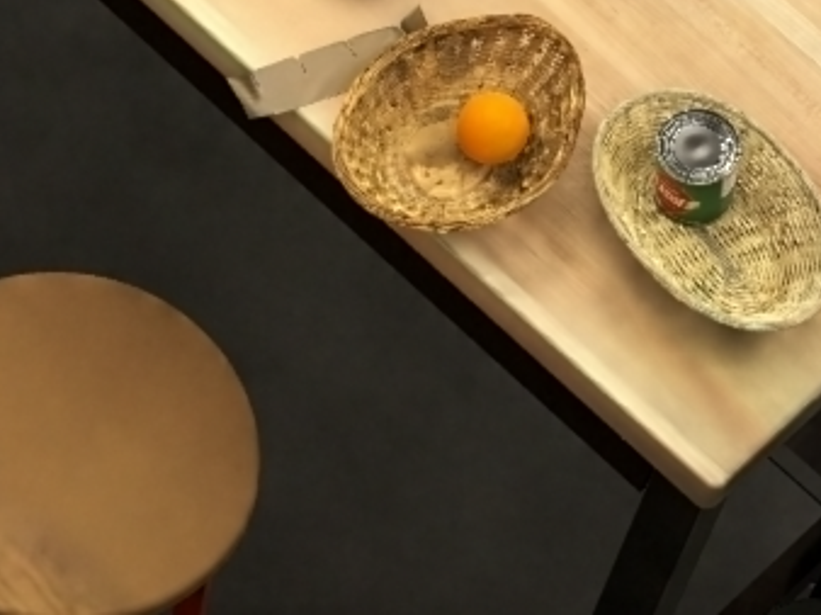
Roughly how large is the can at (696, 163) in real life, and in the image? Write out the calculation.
Physical size ≈ 9.8 cm
Edges: (692, 228), (700, 109)
Size in pixels = √((700 − 692)² + (228 − 109)²) = 119 px
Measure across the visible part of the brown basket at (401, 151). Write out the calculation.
Physical size ≈ 21.4 cm
Edges: (332, 157), (585, 94)
Size in pixels = √((585 − 332)² + (157 − 94)²) = 261 px
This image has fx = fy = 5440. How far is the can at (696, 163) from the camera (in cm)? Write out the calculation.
Distance from the camera = focal length × physical size ÷ size in pixels = 5440 × 9.8 ÷ 119 = 448.0 cm
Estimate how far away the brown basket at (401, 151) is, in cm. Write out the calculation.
Distance from the camera = focal length × physical size ÷ size in pixels = 5440 × 21.4 ÷ 261 = 446.0 cm
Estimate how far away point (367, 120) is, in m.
4.304
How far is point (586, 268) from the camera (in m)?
4.297
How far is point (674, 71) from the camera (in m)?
4.420
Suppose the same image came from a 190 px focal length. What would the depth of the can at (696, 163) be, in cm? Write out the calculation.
Distance from the camera = focal length × physical size ÷ size in pixels = 190 × 9.8 ÷ 119 = 15.6 cm
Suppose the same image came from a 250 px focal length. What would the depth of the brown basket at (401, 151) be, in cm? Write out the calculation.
Distance from the camera = focal length × physical size ÷ size in pixels = 250 × 21.4 ÷ 261 = 20.5 cm
